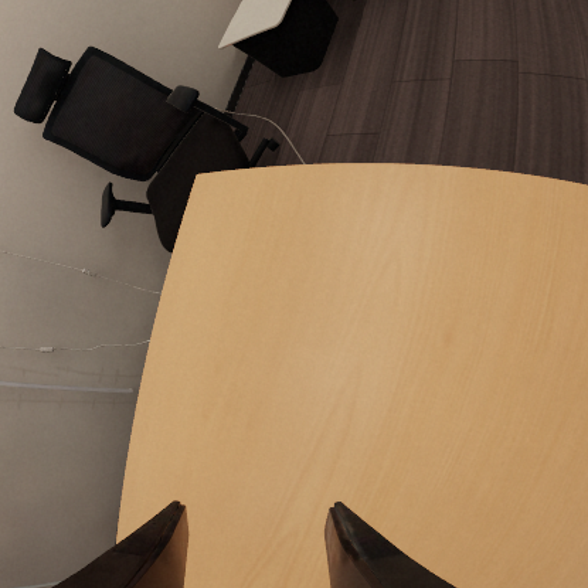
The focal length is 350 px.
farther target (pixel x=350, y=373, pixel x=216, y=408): pixel x=216, y=408
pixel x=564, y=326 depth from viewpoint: 0.209 m
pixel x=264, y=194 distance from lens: 0.438 m
